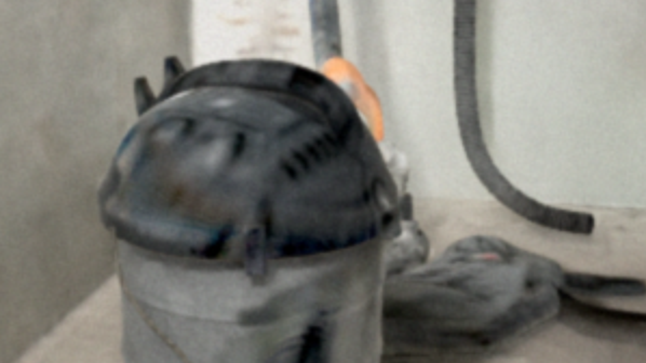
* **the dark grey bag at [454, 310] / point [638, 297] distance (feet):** 1
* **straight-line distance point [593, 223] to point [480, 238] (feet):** 1
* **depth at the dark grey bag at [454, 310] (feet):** 5
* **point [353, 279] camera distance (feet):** 4
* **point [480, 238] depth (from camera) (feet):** 6
